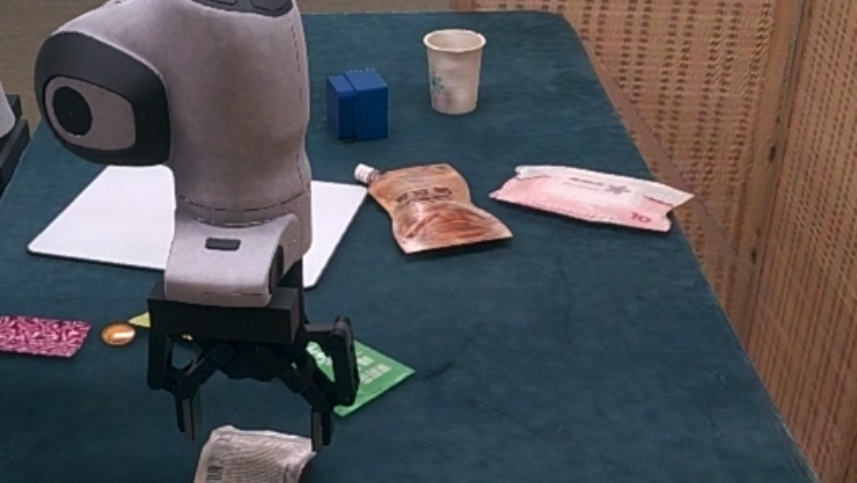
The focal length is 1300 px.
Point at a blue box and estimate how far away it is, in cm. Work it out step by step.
Location: (360, 95)
Edges: (356, 70), (356, 141)
Span in the image = 141 - 70 = 71 px
Actual span ≈ 8.6 cm
Depth = focal length × actual span / span in the image = 1300 × 8.6 / 71 = 157.5 cm
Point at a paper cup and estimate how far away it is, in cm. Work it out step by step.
Location: (448, 57)
Edges: (454, 29), (454, 114)
Span in the image = 114 - 29 = 85 px
Actual span ≈ 10.5 cm
Depth = focal length × actual span / span in the image = 1300 × 10.5 / 85 = 160.6 cm
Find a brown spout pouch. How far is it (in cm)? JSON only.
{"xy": [424, 214], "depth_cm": 130.3}
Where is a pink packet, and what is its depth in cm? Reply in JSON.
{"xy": [57, 332], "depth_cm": 116.7}
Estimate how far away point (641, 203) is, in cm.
133.1
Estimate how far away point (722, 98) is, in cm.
191.7
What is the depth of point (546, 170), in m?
1.399
